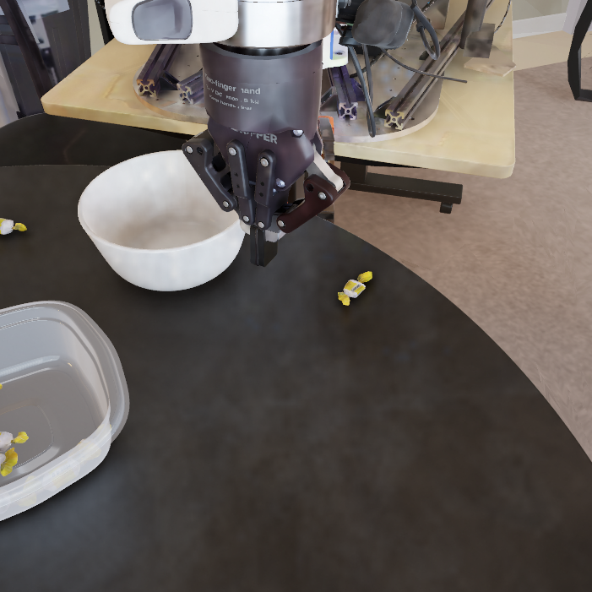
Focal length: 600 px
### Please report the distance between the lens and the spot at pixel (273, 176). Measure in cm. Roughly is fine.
40 cm.

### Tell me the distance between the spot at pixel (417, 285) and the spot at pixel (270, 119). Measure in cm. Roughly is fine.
28 cm.

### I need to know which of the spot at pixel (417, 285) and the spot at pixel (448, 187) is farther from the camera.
The spot at pixel (448, 187).

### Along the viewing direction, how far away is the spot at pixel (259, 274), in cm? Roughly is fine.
59 cm.

